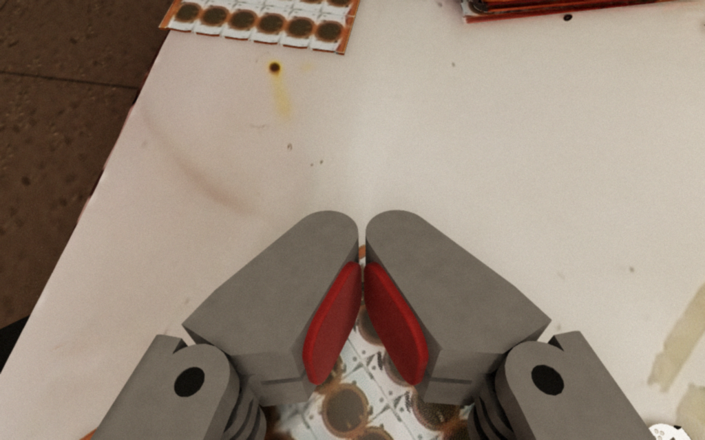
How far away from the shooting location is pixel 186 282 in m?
0.156

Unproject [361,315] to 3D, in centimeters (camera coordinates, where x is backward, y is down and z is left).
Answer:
(-14.6, 4.1, -0.4)

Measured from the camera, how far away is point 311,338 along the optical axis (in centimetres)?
8.1

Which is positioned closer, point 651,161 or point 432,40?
point 651,161

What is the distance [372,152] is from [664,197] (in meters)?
0.142

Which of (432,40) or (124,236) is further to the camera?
(432,40)

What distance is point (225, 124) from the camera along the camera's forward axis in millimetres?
188

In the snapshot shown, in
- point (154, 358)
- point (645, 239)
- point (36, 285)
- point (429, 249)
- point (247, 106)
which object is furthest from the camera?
point (36, 285)

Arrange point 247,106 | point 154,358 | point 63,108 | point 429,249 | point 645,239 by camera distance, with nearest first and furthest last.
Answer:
point 154,358
point 429,249
point 645,239
point 247,106
point 63,108

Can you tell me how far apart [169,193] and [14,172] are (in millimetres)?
1337

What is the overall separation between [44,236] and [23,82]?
64.0cm

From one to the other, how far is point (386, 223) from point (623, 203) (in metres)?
0.135

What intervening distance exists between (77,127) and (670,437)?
149.6 cm

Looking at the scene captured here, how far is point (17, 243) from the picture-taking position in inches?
39.15

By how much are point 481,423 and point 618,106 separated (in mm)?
187

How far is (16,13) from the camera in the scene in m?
1.354

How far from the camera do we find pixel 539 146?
177 millimetres

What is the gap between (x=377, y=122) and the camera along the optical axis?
0.609 feet

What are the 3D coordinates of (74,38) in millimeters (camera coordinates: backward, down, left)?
(-1294, -682, 1044)

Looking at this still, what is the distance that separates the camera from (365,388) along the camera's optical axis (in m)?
0.136

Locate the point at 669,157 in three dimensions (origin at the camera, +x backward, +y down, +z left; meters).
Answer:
(-0.173, -0.031, -0.159)

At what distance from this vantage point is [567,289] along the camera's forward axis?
0.150m

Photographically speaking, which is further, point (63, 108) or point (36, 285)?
point (63, 108)
